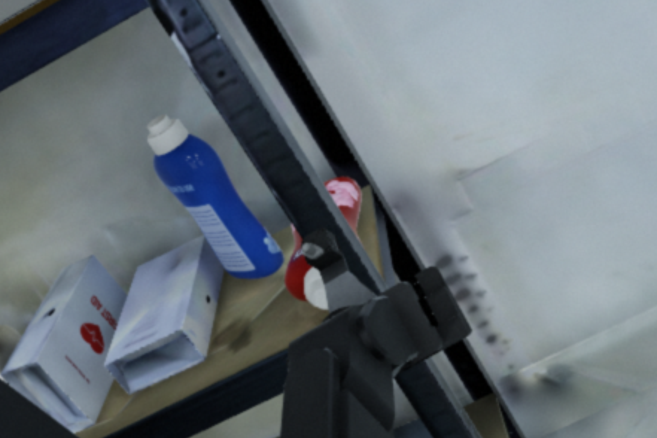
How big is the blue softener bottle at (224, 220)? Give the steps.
Actual span ≈ 19.8 cm
Endpoints: (176, 147), (263, 278)
Span in pixels = √((263 − 176)² + (278 − 147)²) = 157 px
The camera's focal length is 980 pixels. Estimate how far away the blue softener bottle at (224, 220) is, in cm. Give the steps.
Depth = focal length × actual span / span in pixels = 980 × 19.8 / 157 = 123.6 cm
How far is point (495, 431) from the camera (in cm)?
143.4
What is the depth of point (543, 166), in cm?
137.7
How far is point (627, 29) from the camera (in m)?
1.289
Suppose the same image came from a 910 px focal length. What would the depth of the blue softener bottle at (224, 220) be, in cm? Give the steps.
Depth = focal length × actual span / span in pixels = 910 × 19.8 / 157 = 114.8 cm
